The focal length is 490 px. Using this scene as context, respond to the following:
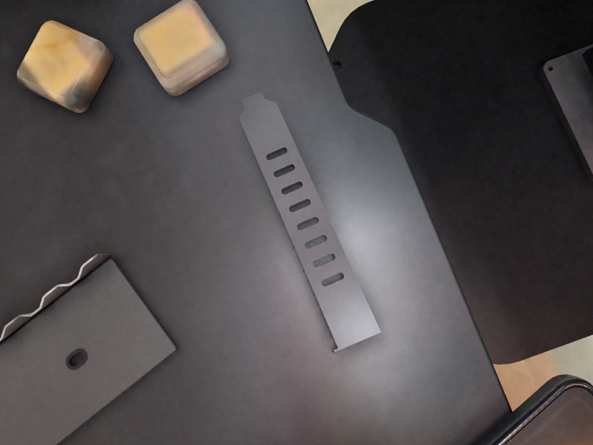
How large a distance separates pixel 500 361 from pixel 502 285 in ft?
0.314

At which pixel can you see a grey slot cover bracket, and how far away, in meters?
(354,313), 0.201 meters

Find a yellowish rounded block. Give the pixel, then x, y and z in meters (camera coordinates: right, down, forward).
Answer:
[60,55], at (-0.106, -0.075, 0.220)

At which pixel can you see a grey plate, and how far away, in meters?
[29,414], 0.210 meters

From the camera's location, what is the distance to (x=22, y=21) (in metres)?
0.239

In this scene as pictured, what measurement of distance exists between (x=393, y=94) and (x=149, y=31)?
1.675ft

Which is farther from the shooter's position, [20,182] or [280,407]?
[20,182]

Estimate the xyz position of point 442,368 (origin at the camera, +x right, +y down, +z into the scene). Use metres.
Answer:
(0.061, 0.061, 0.207)

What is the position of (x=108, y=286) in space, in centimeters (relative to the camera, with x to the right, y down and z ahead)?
(-8.3, 2.8, 21.6)

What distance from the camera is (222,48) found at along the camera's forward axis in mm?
219

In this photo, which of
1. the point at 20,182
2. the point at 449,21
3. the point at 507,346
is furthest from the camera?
the point at 449,21

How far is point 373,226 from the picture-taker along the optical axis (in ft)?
0.711

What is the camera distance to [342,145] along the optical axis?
222mm

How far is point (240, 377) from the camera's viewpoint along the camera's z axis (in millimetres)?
210

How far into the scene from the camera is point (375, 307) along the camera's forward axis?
212 millimetres

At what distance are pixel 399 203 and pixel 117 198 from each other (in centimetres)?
12.7

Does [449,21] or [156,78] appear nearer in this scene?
[156,78]

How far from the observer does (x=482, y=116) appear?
67.1 centimetres

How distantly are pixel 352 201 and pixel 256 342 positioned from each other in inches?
2.93

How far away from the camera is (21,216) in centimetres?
22.5
